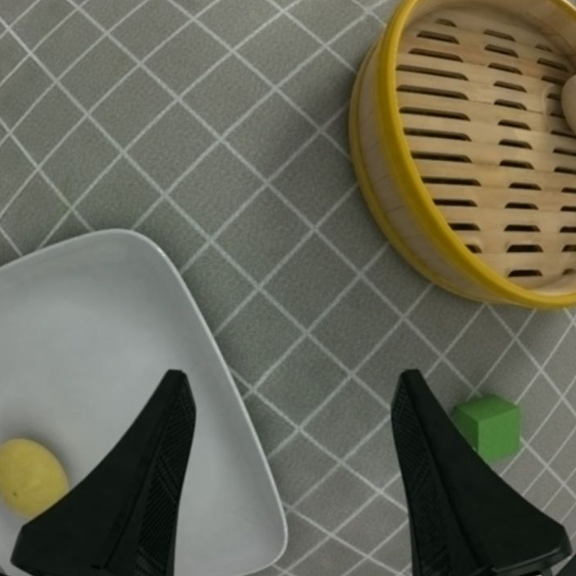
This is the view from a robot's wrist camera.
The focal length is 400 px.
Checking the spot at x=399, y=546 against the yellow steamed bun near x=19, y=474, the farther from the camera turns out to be the spot at x=399, y=546.
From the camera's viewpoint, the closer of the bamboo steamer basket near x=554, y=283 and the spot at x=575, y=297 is the spot at x=575, y=297.
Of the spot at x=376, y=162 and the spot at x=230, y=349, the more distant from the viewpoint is the spot at x=230, y=349.
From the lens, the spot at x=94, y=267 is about 211 mm away.
